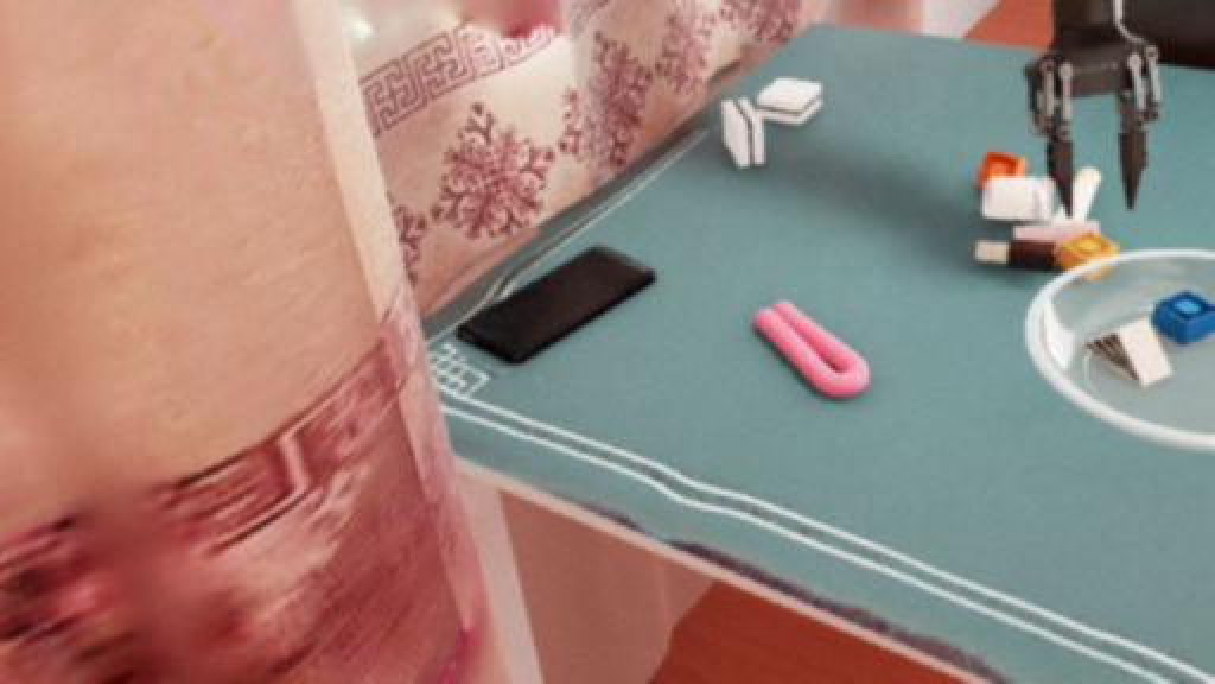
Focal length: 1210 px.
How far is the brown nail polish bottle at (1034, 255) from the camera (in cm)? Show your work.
Real span ~ 3.6 cm
Edge pixels: (1008, 253), (1055, 258)
Span in the image = sqrt((1055 - 1008)**2 + (258 - 253)**2) = 47 px
Depth = focal length * real span / span in the image = 1210 * 3.6 / 47 = 92.7 cm
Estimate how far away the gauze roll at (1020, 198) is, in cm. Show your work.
Real span ~ 6.1 cm
Edge pixels: (982, 198), (1053, 198)
Span in the image = 1053 - 982 = 71 px
Depth = focal length * real span / span in the image = 1210 * 6.1 / 71 = 104.0 cm
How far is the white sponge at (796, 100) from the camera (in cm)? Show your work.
Real span ~ 6.7 cm
Edge pixels: (757, 100), (820, 100)
Span in the image = 820 - 757 = 63 px
Depth = focal length * real span / span in the image = 1210 * 6.7 / 63 = 128.7 cm
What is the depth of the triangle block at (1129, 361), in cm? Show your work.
Real span ~ 4.1 cm
Edge pixels: (1115, 330), (1139, 384)
Span in the image = sqrt((1139 - 1115)**2 + (384 - 330)**2) = 59 px
Depth = focal length * real span / span in the image = 1210 * 4.1 / 59 = 84.1 cm
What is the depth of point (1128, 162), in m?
0.93
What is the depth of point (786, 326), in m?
0.95
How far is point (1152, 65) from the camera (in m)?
0.90
